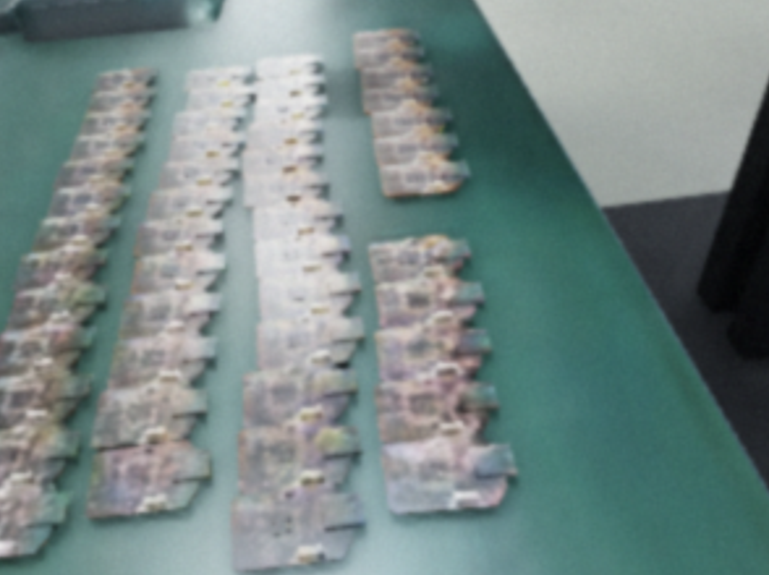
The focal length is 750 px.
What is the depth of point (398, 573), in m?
0.327
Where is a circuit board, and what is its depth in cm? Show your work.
Position in the image: (176, 171)
Endpoints: (159, 175), (240, 168)
Apparent size = √((240 − 159)² + (175 − 168)²) = 81 px
Actual size ≈ 6.4 cm
Distance from the camera = focal length × actual size ÷ apparent size = 750 × 6.4 ÷ 81 = 59.3 cm
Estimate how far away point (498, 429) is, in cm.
37.6
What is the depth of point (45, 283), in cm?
49.5
